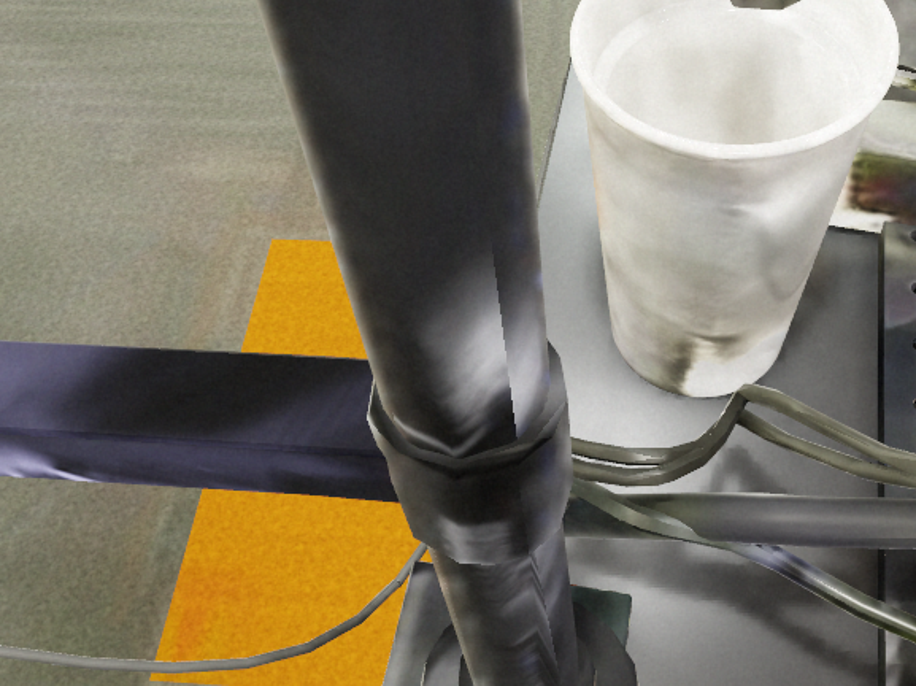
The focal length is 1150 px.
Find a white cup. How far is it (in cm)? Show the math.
Pixel: (726, 94)
Endpoints: (584, 105), (834, 209)
Apparent size = √((834 − 584)² + (209 − 105)²) = 271 px
Real size ≈ 8.2 cm
Depth = focal length × real size / apparent size = 1150 × 8.2 / 271 = 34.8 cm
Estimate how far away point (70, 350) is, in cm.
22.5
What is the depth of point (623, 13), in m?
0.353
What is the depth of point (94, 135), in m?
1.741
